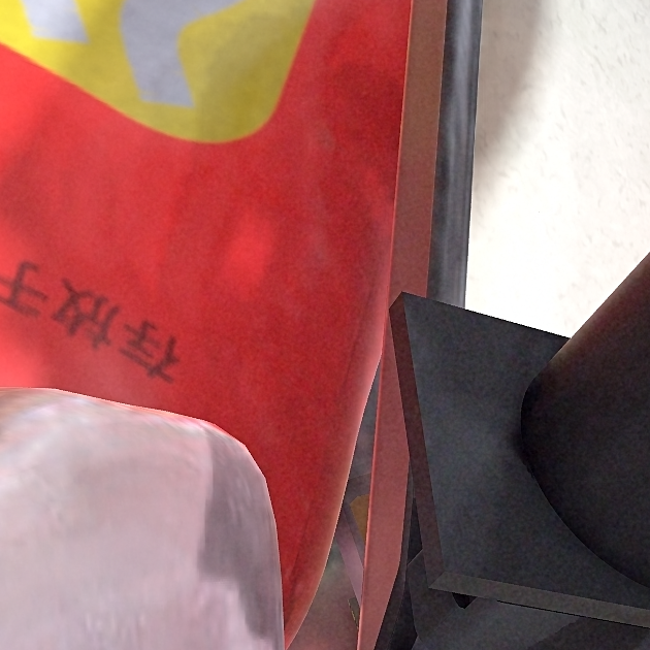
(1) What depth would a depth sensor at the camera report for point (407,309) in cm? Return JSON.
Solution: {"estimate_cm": 25.8}
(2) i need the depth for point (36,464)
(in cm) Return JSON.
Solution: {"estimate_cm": 23.4}
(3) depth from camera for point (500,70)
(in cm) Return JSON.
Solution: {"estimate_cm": 43.3}
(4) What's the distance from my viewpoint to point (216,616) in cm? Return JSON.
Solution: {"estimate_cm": 27.9}
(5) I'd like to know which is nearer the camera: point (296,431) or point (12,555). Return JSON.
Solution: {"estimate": "point (12,555)"}
